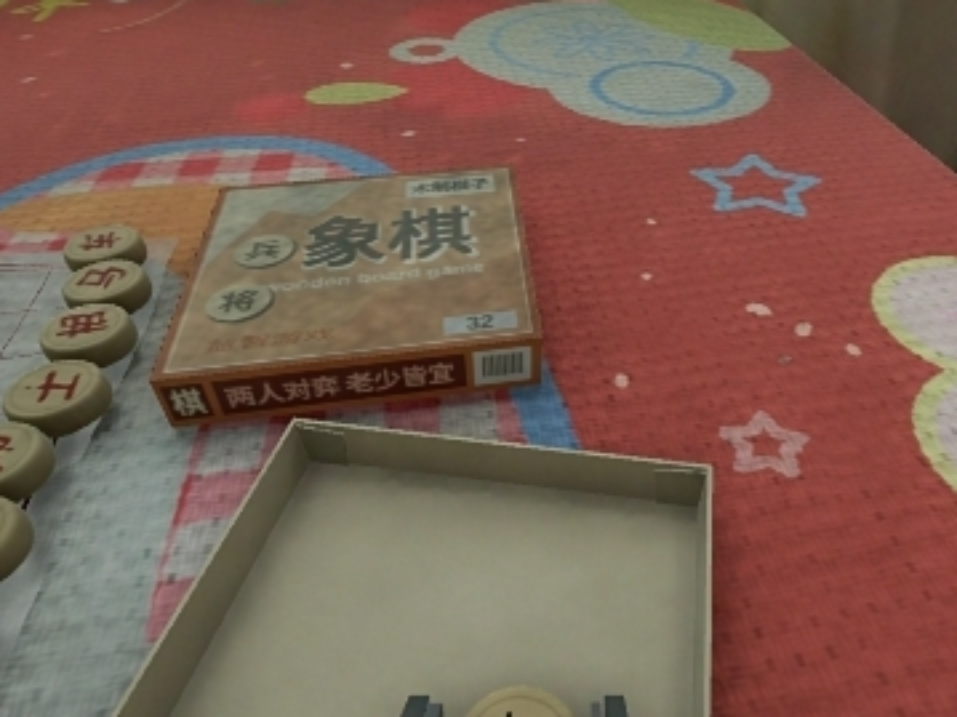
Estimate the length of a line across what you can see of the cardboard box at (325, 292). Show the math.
Physical span ≈ 12.2 cm
Opposite edges: (176, 310), (530, 268)
Span in the image = √((530 − 176)² + (310 − 268)²) = 356 px
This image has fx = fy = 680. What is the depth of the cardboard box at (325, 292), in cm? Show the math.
Distance from the camera = focal length × physical span ÷ span in the image = 680 × 12.2 ÷ 356 = 23.3 cm
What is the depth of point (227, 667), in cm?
16.3
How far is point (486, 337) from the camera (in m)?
0.224
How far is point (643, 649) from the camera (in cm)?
16.7
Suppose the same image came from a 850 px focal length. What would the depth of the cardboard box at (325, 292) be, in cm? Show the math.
Distance from the camera = focal length × physical span ÷ span in the image = 850 × 12.2 ÷ 356 = 29.1 cm
